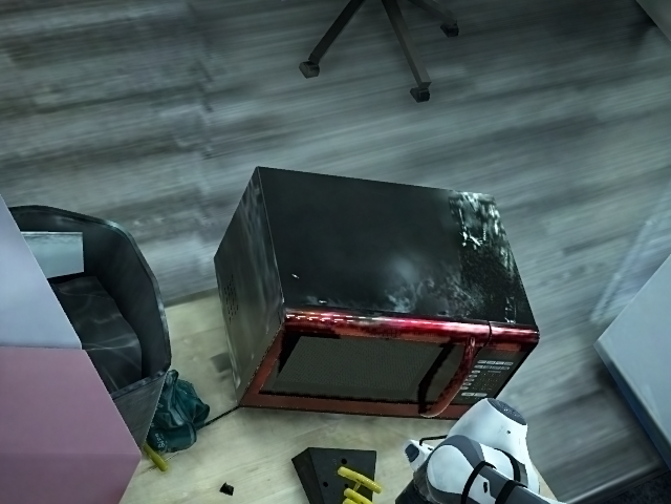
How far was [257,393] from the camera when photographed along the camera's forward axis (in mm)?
2399

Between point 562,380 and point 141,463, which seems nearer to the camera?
point 141,463

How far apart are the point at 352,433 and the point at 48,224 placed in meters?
0.69

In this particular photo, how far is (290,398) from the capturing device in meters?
2.43

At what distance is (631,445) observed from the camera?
3.92 m

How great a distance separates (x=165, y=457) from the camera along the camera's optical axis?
234.7 cm

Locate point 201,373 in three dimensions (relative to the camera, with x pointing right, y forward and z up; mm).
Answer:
(-237, 2481, -215)

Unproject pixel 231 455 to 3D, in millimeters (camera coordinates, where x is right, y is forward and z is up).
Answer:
(-179, 2397, -348)

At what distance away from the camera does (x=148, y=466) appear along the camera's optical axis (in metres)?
2.33

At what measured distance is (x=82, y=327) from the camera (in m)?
2.23

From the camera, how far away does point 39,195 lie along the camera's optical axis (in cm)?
372.9

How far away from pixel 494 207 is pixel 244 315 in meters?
0.52

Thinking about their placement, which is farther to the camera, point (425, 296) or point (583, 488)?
point (583, 488)

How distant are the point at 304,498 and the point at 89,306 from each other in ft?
1.65

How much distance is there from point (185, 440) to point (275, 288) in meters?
0.30

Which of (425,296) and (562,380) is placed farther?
(562,380)

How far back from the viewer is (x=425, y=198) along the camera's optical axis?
2554mm
